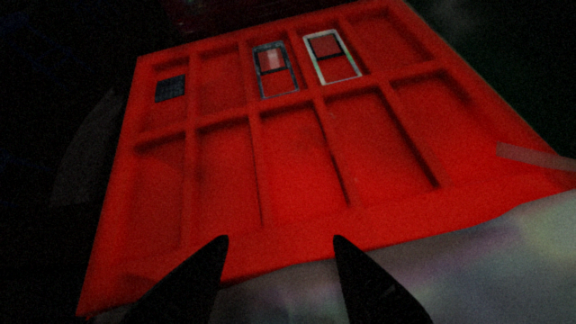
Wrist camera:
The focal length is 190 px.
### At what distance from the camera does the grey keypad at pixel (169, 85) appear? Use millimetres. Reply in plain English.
The grey keypad at pixel (169, 85) sits 305 millimeters from the camera.

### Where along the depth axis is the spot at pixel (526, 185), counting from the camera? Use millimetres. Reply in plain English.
The range from the camera to the spot at pixel (526, 185) is 161 millimeters.

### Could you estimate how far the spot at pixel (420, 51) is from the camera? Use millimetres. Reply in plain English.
From where the picture was taken, the spot at pixel (420, 51) is about 263 millimeters away.

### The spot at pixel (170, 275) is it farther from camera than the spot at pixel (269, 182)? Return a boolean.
false

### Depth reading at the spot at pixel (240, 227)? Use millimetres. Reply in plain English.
Relative to the camera, the spot at pixel (240, 227) sits at a depth of 193 millimeters.

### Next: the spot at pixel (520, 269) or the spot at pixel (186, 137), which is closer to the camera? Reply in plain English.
Comparing how far the spot at pixel (520, 269) and the spot at pixel (186, 137) are from the camera, the nearer is the spot at pixel (520, 269).

